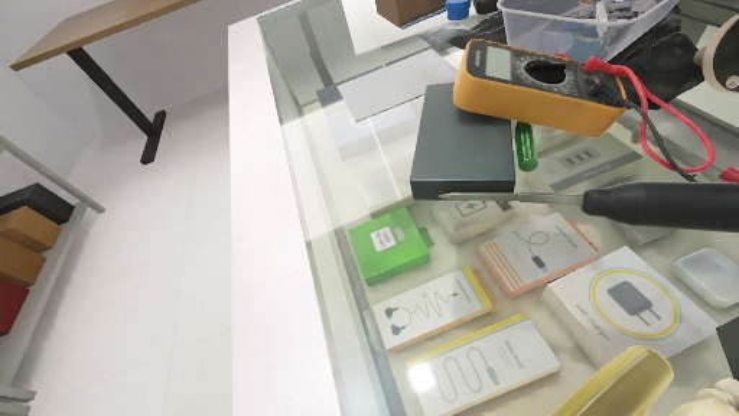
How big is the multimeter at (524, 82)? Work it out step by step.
True span ~ 14.1 cm
Edge pixels: (458, 68), (633, 106)
Apparent span = sqrt((633 - 458)**2 + (106 - 68)**2) = 179 px
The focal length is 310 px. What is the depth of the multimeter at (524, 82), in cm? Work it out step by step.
Distance from the camera = focal length * true span / apparent span = 310 * 14.1 / 179 = 24.4 cm
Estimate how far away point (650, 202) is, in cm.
20.4
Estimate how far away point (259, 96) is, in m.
0.498
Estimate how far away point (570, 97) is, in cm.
25.8
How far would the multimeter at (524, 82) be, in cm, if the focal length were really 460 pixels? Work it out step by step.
Distance from the camera = focal length * true span / apparent span = 460 * 14.1 / 179 = 36.2 cm
